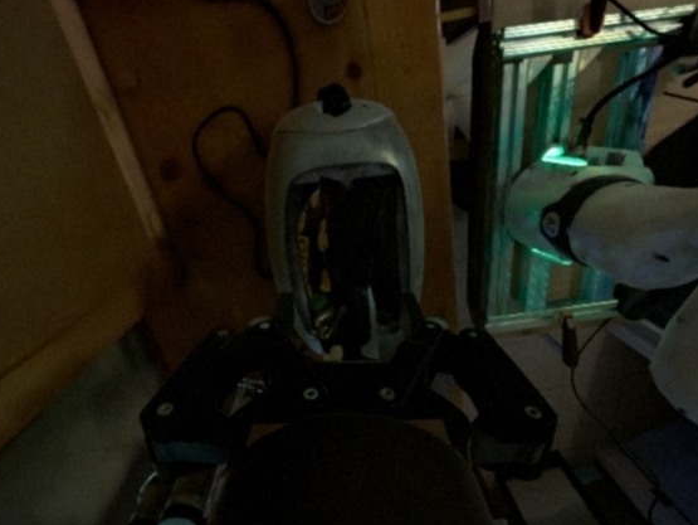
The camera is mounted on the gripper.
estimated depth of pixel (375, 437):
77 mm.
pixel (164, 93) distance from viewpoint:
410 mm.
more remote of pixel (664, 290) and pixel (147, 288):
Pixel (664, 290).
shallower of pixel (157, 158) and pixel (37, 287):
Pixel (37, 287).
